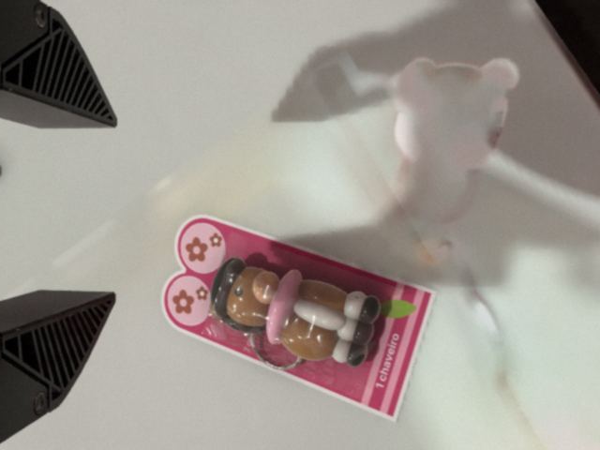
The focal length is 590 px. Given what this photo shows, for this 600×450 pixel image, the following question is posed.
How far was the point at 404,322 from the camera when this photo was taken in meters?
0.261

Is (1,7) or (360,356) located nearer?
(1,7)

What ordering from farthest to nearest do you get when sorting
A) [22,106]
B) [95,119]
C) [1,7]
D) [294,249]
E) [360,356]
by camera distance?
[294,249], [360,356], [95,119], [22,106], [1,7]

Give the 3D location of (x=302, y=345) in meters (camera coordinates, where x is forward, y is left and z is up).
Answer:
(0.253, -0.001, -0.052)

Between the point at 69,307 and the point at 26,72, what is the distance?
2.48 inches

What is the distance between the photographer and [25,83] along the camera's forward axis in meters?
0.139

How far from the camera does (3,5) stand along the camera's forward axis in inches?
4.95

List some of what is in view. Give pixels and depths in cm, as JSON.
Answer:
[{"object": "pink keychain card", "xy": [316, 299], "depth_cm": 25.1}]

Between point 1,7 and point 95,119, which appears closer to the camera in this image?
point 1,7

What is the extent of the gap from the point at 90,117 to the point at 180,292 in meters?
0.144

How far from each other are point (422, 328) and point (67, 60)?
178 millimetres

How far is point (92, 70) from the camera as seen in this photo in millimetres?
170

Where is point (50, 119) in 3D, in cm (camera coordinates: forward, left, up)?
(17.1, 7.4, 3.1)

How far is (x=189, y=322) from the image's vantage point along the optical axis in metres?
0.297

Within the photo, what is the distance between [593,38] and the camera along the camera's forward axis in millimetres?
915

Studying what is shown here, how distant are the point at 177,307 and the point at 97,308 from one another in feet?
0.403

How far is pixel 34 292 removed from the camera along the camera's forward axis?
185mm

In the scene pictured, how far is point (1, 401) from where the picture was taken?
0.127 m
